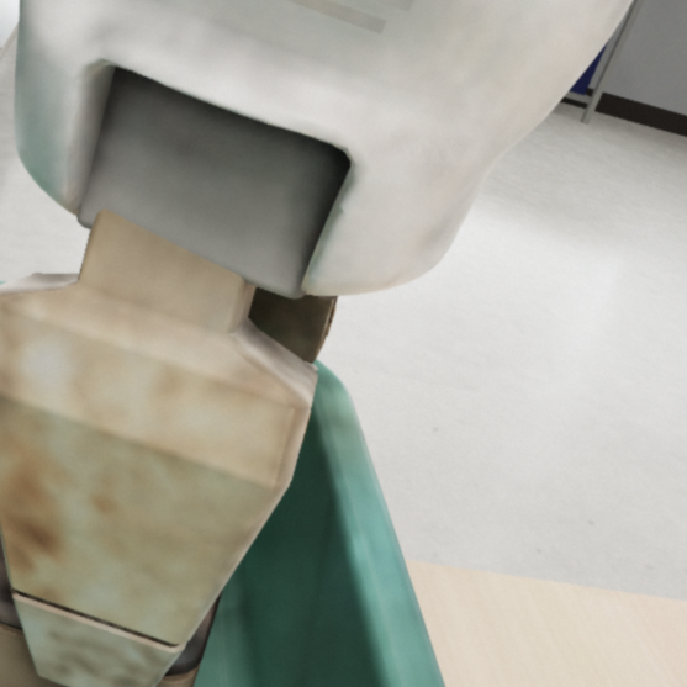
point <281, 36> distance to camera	11 centimetres
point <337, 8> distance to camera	11 centimetres
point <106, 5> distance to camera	11 centimetres
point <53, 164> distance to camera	12 centimetres
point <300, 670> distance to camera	20 centimetres
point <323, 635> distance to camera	19 centimetres
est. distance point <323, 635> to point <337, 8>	13 centimetres
